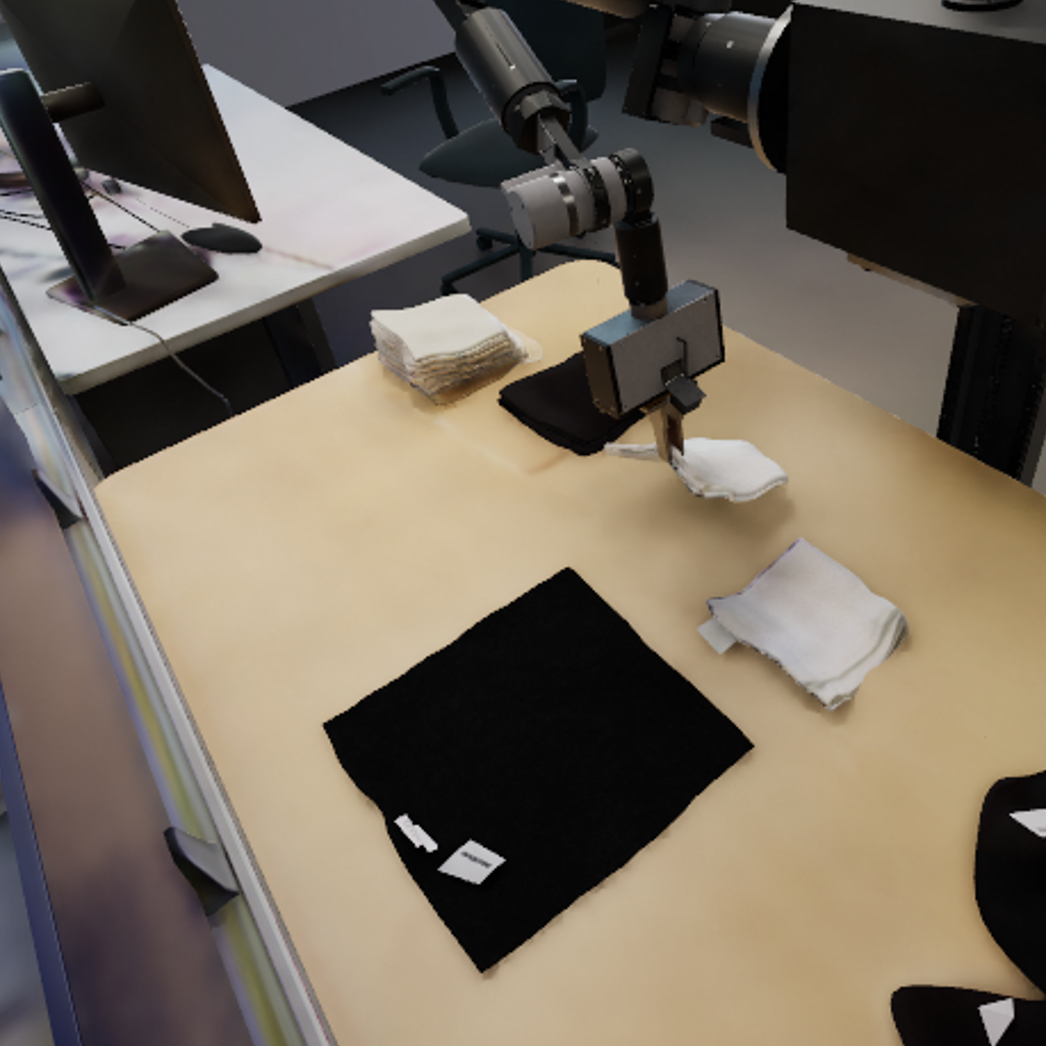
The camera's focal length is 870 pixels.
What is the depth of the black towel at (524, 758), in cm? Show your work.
Actual span ≈ 30.8 cm
Opposite edges: (396, 853), (660, 658)
Apparent span = √((660 − 396)² + (853 − 658)²) = 328 px
Distance from the camera = focal length × actual span ÷ apparent span = 870 × 30.8 ÷ 328 = 81.7 cm
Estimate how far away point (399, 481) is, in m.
1.163
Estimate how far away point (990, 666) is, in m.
0.845
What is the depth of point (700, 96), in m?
1.104
